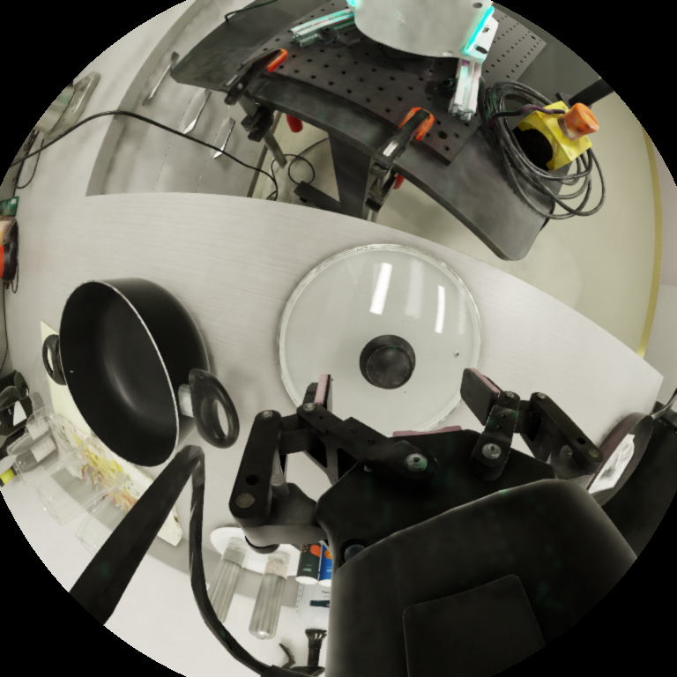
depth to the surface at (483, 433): 0.074 m.
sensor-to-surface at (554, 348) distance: 0.285 m.
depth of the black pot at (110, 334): 0.297 m.
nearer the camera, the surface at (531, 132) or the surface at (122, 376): The surface at (531, 132).
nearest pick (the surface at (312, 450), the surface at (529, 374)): The surface at (312, 450).
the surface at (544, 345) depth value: 0.285 m.
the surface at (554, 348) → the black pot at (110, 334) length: 0.688 m.
